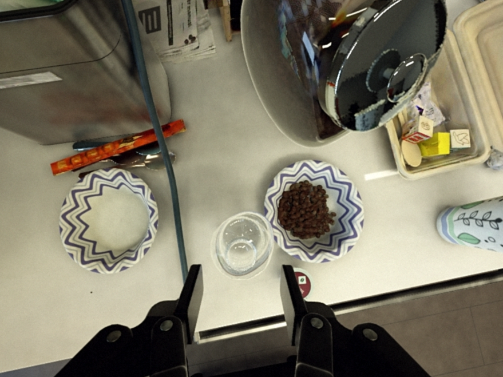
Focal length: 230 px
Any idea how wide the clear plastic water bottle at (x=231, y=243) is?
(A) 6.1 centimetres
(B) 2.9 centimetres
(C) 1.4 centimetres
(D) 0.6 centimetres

A

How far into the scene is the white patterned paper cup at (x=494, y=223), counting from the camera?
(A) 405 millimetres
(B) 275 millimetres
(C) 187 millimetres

B

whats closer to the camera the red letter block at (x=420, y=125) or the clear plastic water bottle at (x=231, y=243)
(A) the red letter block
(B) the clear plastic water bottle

B

